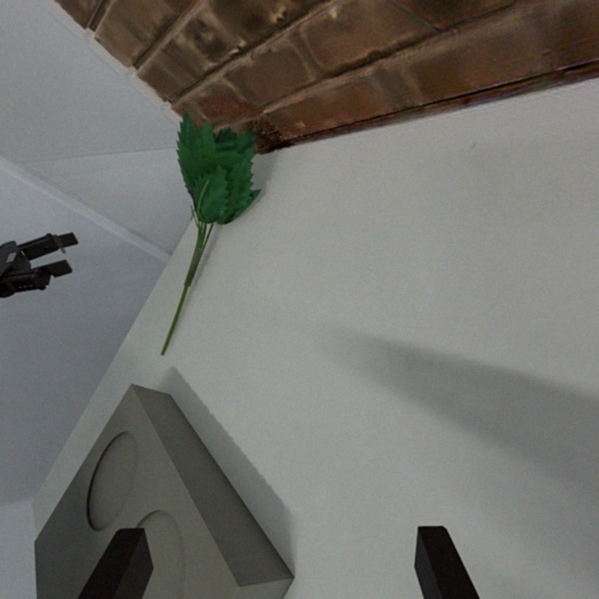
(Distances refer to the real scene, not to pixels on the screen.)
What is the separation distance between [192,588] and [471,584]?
195 millimetres

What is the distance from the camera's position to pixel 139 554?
87 millimetres

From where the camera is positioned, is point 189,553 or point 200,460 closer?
point 189,553

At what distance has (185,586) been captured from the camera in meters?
0.208

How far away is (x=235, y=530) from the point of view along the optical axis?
0.228 m

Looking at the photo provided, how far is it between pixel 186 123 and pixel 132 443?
366 mm

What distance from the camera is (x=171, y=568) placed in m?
0.224

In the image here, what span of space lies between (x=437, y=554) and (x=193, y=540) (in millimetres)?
192

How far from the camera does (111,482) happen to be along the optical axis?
311mm

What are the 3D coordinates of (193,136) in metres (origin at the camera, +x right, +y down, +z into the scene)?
(-0.131, -0.200, 0.423)

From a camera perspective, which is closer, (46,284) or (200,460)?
(200,460)

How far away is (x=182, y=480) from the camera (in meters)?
0.250

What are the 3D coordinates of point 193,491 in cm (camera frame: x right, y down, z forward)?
(-7.5, 13.6, 24.4)

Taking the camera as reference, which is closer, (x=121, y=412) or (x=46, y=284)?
(x=121, y=412)

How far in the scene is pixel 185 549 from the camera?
0.722ft

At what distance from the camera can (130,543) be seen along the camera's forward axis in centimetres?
8.7

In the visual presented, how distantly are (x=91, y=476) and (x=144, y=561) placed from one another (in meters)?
0.308

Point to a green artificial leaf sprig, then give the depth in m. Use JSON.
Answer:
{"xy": [204, 152], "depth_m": 0.426}
